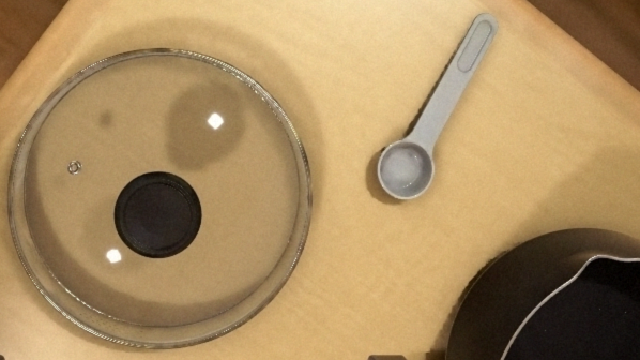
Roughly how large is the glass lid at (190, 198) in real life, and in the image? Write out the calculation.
True size ≈ 20.5 cm
Edge pixels: (7, 198), (312, 198)
Size in the image = 312 - 7 = 305 px
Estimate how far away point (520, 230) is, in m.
0.582
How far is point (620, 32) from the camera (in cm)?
137.1
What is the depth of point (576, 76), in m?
0.577
